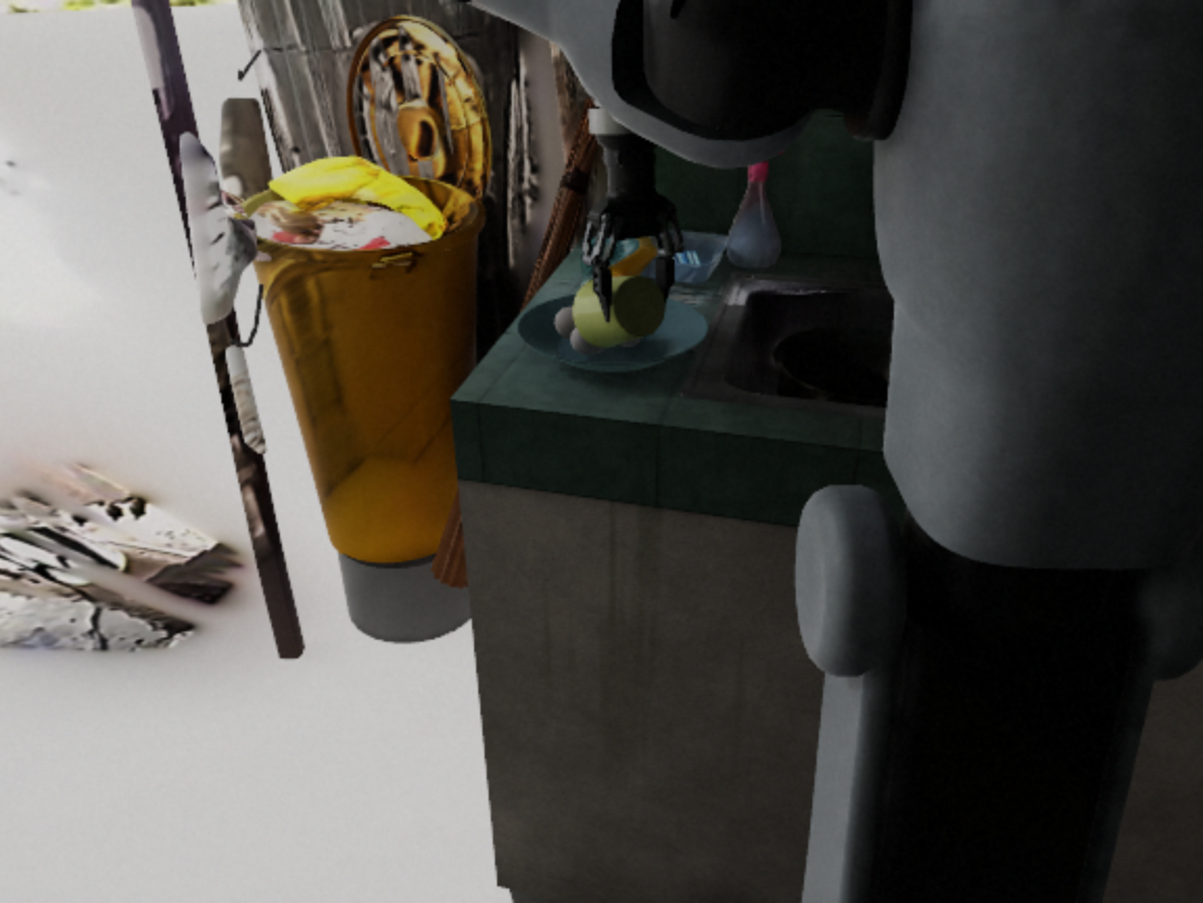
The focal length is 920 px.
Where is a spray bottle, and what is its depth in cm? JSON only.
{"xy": [750, 241], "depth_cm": 137.8}
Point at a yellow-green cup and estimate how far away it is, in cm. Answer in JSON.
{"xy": [644, 308], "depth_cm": 99.7}
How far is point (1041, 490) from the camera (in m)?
0.525
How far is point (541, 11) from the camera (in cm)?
52.5
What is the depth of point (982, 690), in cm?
64.5
